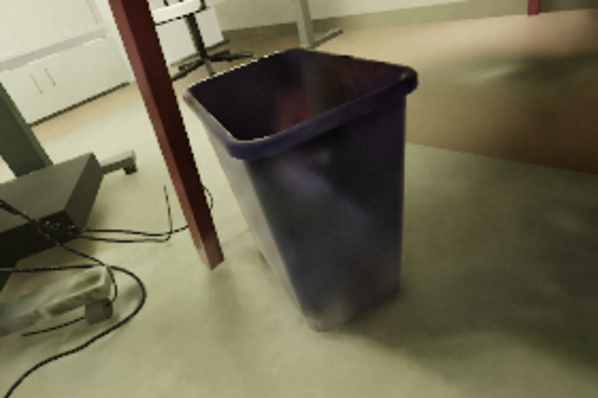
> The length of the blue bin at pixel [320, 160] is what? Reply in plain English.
The real-world length of the blue bin at pixel [320, 160] comes to approximately 478 millimetres.
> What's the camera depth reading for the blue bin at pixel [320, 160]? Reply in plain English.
Relative to the camera, the blue bin at pixel [320, 160] sits at a depth of 399 millimetres.
